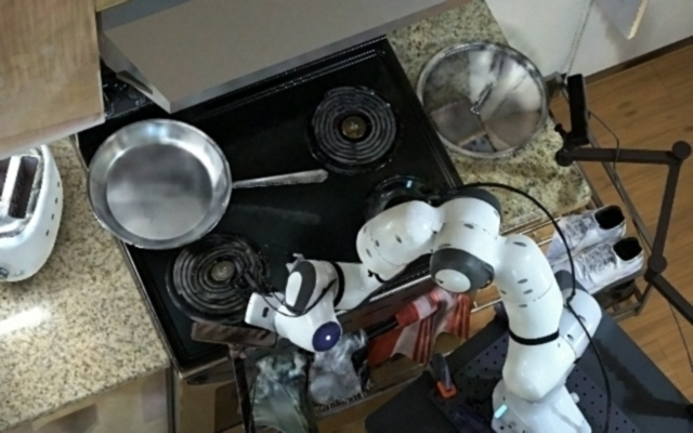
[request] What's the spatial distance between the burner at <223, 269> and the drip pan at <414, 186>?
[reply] 0.49 metres
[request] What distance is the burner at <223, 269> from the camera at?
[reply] 4.26 metres
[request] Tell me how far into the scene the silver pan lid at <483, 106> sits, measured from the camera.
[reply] 4.57 metres
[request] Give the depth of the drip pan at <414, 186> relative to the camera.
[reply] 4.45 metres
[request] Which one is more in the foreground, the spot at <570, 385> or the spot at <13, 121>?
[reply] the spot at <13, 121>
